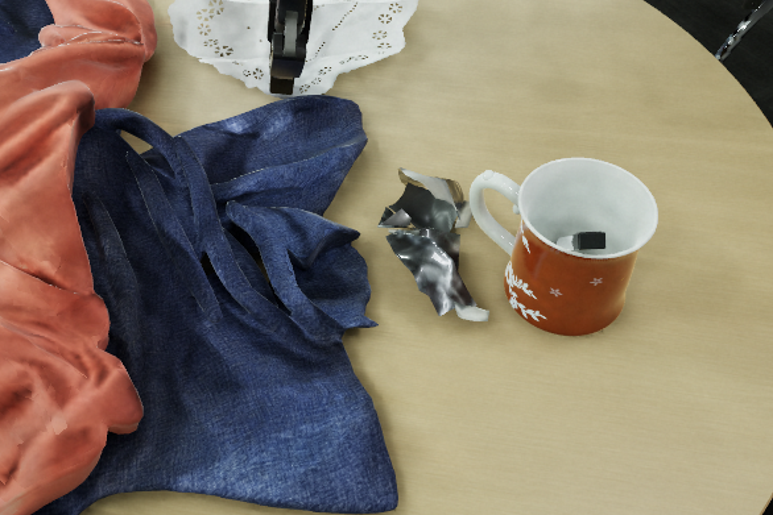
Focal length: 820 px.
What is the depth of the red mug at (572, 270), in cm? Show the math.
Physical size ≈ 12.6 cm
Endpoints: (556, 160), (583, 335)
Size in pixels = √((583 - 556)² + (335 - 160)²) = 177 px
Depth = focal length · physical size / size in pixels = 820 · 12.6 / 177 = 58.4 cm
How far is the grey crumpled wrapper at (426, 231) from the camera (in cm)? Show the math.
Physical size ≈ 11.2 cm
Endpoints: (416, 172), (441, 315)
Size in pixels = √((441 - 416)² + (315 - 172)²) = 145 px
Depth = focal length · physical size / size in pixels = 820 · 11.2 / 145 = 63.3 cm
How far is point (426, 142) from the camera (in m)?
0.72
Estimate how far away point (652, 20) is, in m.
0.83
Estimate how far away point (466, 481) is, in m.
0.52
